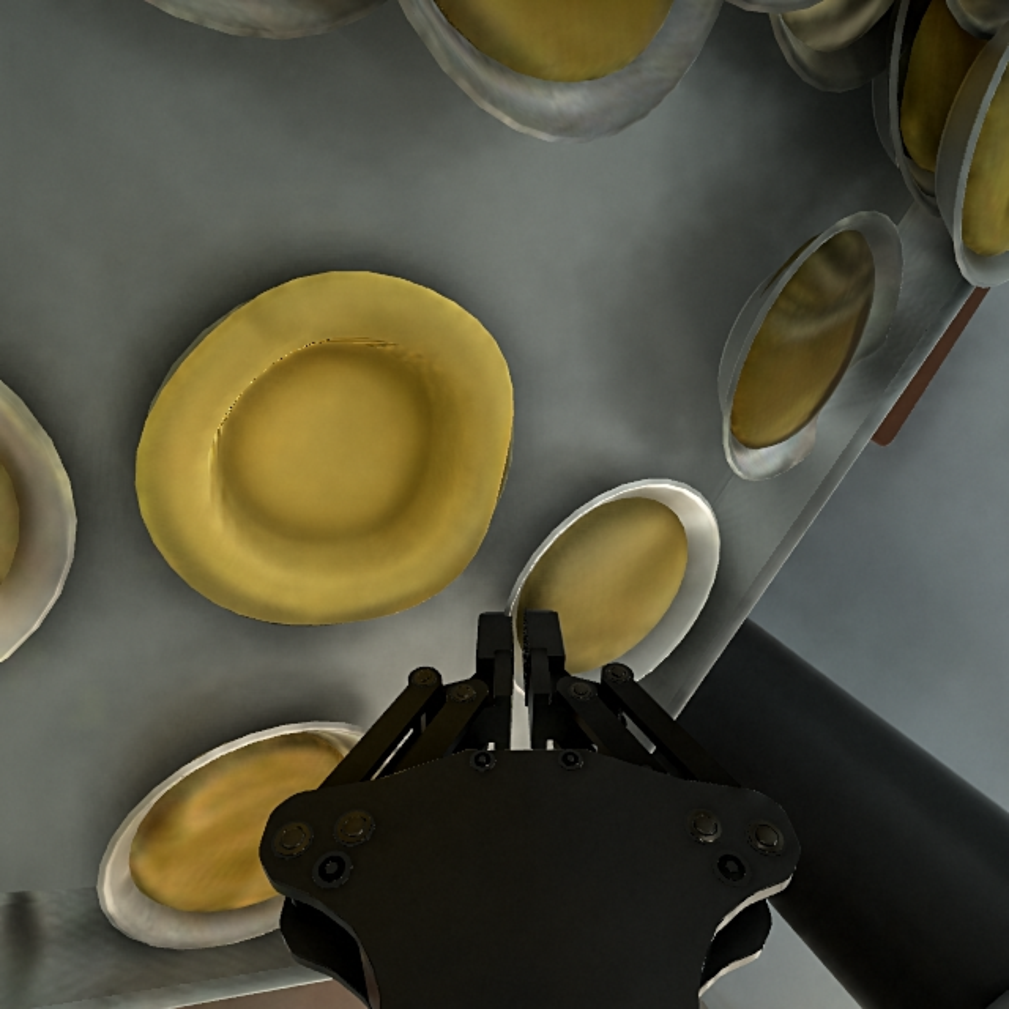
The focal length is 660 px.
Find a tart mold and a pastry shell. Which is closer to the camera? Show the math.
Tart mold: at (765, 426), depth ≈ 18.4 cm
Pastry shell: at (278, 462), depth ≈ 13.8 cm
Comparison: 13.8 < 18.4
Closer to the camera: pastry shell
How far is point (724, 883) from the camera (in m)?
0.105
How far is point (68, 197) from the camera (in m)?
0.104
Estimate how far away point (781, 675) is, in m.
0.416
